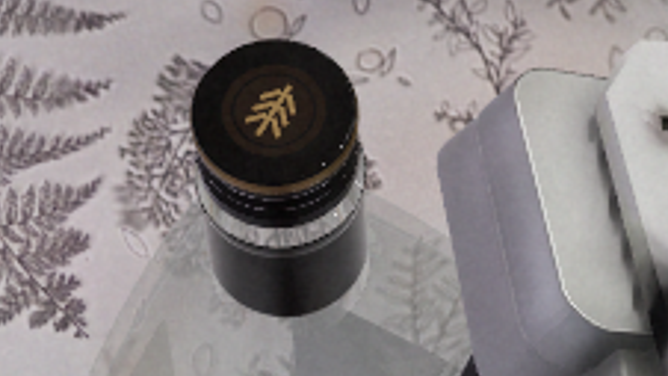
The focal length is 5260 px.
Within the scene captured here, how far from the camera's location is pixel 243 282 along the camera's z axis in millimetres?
940

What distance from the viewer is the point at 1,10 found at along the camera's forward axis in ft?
4.062

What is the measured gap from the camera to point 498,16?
4.042ft

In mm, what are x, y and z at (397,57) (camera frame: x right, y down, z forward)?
(15, -30, 1228)

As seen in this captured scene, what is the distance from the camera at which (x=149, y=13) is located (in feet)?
4.055

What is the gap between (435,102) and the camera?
1222 mm

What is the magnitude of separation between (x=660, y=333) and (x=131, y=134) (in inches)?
21.16

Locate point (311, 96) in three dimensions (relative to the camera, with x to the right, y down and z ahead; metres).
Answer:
(-0.004, -0.016, 0.910)

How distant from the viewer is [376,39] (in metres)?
1.230

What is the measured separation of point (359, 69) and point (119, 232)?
0.069 metres

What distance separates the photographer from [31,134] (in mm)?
1222

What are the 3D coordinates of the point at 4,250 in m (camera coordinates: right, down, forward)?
(-0.076, 0.014, 1.209)

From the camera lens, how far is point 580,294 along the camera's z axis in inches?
27.35

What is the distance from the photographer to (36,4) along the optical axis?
123.8cm
